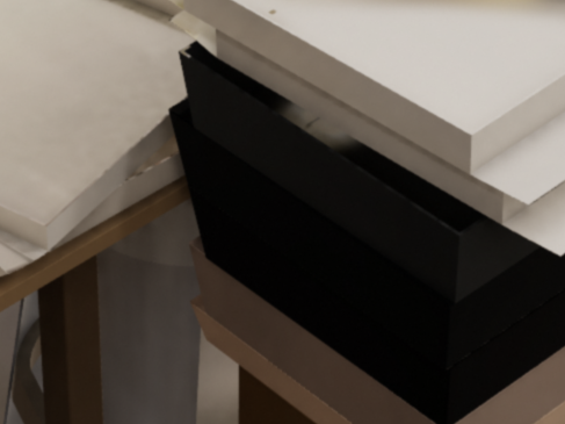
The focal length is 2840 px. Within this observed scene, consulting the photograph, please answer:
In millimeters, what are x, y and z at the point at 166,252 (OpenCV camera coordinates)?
(-109, 38, 2663)

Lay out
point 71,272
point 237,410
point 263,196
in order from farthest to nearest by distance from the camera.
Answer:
point 237,410
point 71,272
point 263,196

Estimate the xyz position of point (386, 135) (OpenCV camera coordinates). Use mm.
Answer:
(79, -58, 2150)

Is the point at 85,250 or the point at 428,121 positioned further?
the point at 85,250

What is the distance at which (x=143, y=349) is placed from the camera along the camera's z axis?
8.951 feet

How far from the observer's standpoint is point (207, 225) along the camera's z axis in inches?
93.00

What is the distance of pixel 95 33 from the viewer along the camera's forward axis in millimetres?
2482

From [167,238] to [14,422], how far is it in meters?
0.550

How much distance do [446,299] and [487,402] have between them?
14.5 cm

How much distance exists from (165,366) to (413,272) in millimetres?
612

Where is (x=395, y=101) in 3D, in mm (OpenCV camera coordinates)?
(84, -82, 2115)

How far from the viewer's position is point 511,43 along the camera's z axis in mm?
2215

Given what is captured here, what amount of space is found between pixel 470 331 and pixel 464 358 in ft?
0.084

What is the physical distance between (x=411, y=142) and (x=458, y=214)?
0.113 meters

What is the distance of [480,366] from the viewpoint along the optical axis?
2224mm

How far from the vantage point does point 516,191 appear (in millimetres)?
2071

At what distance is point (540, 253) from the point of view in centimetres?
220.5

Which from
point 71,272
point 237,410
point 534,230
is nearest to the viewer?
point 534,230

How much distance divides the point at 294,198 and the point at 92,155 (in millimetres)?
205

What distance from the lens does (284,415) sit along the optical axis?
241.1 cm

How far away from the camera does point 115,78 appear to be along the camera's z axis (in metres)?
2.434

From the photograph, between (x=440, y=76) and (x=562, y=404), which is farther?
(x=562, y=404)

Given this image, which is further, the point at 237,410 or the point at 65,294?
the point at 237,410
